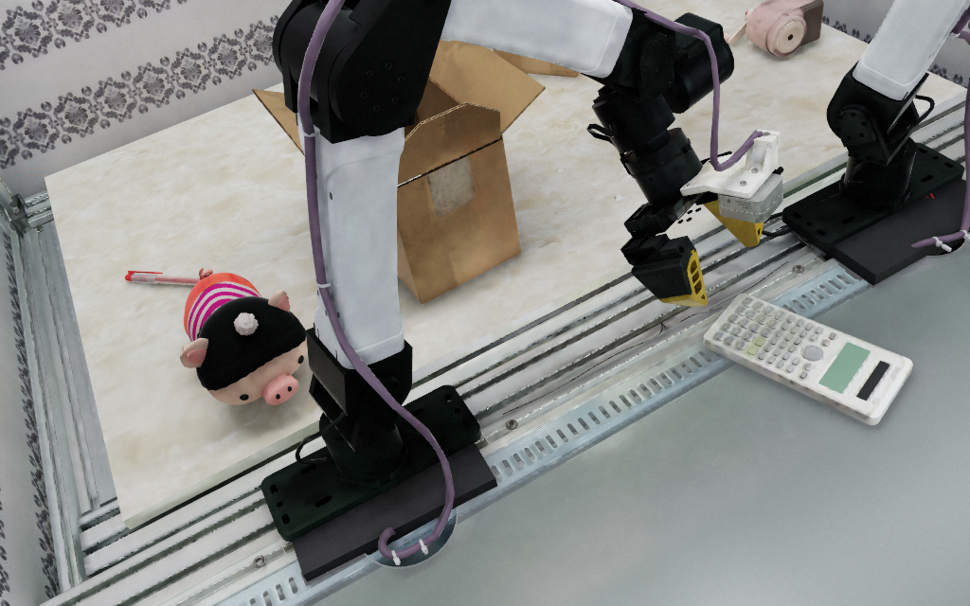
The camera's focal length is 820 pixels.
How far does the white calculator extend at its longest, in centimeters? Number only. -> 17.1
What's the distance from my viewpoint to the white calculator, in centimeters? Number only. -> 73.1
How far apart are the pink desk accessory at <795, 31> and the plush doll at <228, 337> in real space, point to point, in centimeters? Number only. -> 85.6
